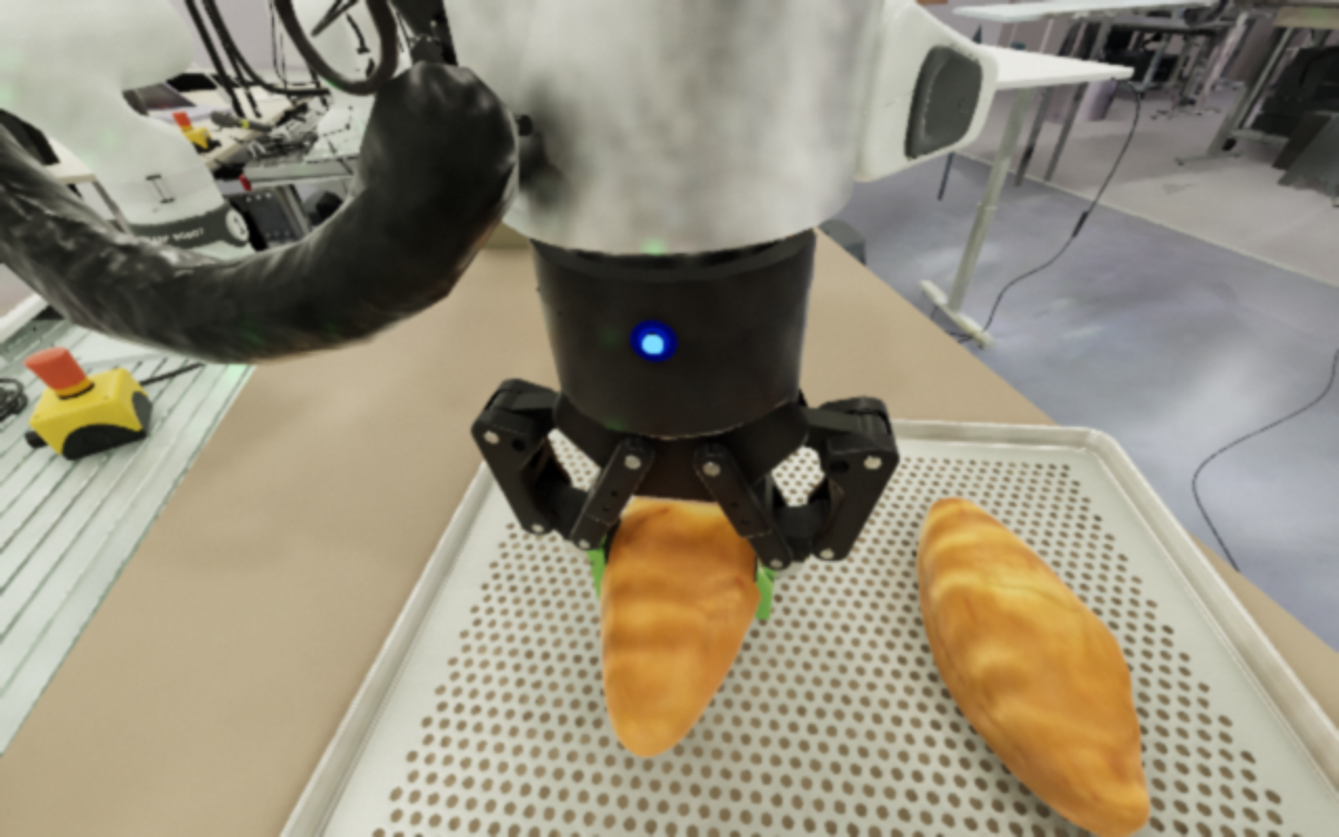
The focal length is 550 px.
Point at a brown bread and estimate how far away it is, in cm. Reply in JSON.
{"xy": [1024, 626], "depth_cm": 22.8}
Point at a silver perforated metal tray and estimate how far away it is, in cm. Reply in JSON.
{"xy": [1273, 704], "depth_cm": 23.7}
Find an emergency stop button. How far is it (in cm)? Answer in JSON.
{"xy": [88, 402], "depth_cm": 56.6}
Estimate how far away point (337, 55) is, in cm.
152.7
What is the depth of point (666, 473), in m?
0.187
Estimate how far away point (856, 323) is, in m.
0.505
